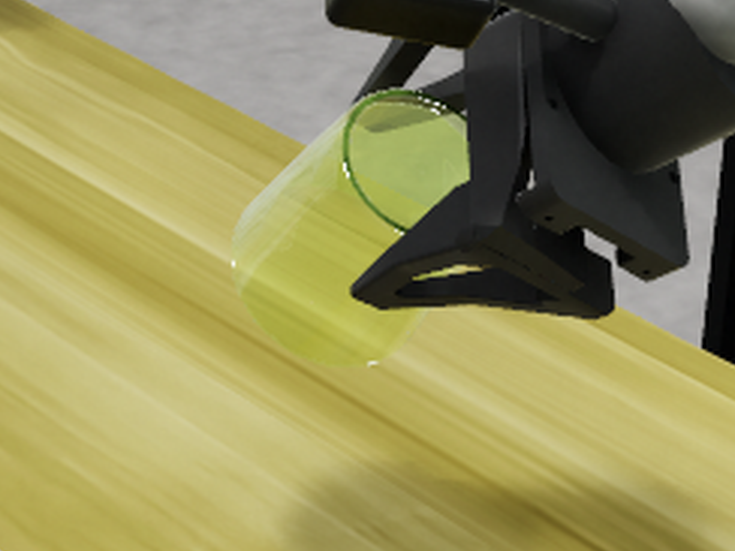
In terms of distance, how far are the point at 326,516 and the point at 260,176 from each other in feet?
0.887

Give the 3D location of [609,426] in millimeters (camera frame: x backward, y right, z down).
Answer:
(-818, 99, 61)

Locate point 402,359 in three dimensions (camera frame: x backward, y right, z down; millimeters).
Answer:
(-859, 15, 36)

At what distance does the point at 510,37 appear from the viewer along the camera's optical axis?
580 mm

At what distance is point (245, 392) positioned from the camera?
838 mm

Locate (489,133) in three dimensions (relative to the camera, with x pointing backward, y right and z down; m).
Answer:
(-0.575, 0.035, -0.040)

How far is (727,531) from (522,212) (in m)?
0.250

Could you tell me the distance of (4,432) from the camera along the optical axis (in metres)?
0.814

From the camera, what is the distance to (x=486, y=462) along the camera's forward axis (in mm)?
797

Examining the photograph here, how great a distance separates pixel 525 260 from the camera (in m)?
0.574

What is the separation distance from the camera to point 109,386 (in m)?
0.841

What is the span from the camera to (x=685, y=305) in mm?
2276

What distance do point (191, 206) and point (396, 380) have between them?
176 mm

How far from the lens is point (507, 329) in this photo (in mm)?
879

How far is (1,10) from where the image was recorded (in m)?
1.162
